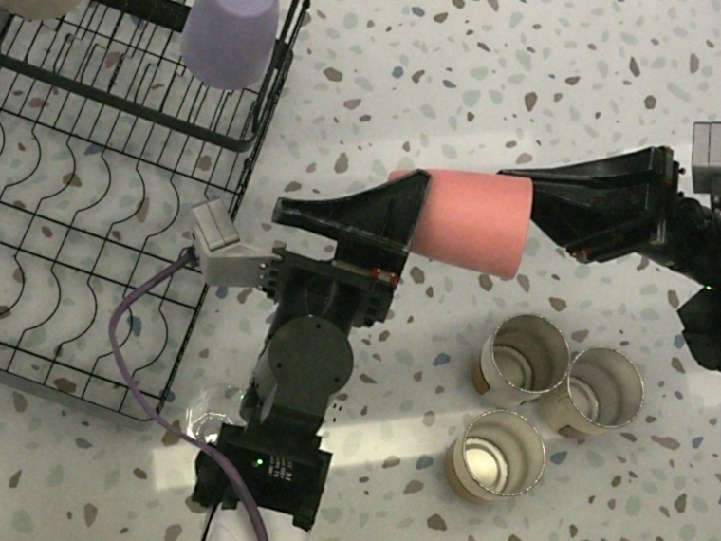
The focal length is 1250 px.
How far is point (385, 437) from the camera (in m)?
1.187
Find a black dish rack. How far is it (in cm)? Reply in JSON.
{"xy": [143, 8], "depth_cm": 126.0}
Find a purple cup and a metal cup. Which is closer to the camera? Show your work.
Purple cup: pixel (224, 40), depth ≈ 99.4 cm
Metal cup: pixel (590, 407), depth ≈ 123.8 cm
Comparison: 99.4 < 123.8
Answer: purple cup
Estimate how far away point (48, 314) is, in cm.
116.6
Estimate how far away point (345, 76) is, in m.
1.325
